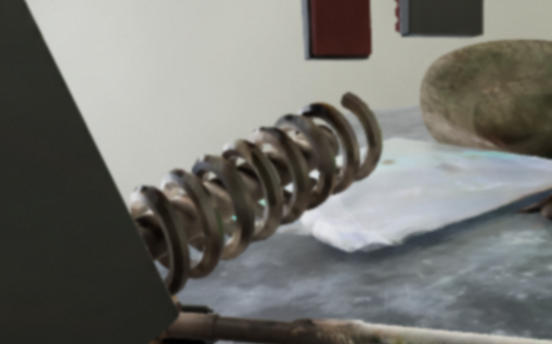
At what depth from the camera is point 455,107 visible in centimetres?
59.7

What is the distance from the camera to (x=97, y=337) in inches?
3.14

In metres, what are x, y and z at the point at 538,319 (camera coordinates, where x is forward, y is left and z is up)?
(0.325, -0.114, -0.064)

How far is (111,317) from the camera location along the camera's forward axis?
3.18 inches

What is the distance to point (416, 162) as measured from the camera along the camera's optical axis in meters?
0.570

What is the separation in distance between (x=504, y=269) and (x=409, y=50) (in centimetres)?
179.9

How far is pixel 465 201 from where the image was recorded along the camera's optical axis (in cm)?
48.2

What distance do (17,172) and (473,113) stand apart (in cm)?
55.1

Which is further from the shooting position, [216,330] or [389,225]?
[389,225]

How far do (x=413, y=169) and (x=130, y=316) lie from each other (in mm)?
475

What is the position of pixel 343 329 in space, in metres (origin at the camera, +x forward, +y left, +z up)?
(0.243, -0.022, -0.053)

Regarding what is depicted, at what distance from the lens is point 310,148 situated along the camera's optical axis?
0.123 metres

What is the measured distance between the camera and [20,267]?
7.2 centimetres

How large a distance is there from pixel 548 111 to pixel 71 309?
21.88 inches

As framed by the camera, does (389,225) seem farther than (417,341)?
Yes

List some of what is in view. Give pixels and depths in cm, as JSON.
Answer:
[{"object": "coil spring", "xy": [177, 226], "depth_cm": 9.7}]

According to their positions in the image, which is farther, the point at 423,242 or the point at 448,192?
the point at 448,192

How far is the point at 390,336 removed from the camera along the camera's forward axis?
0.239 metres
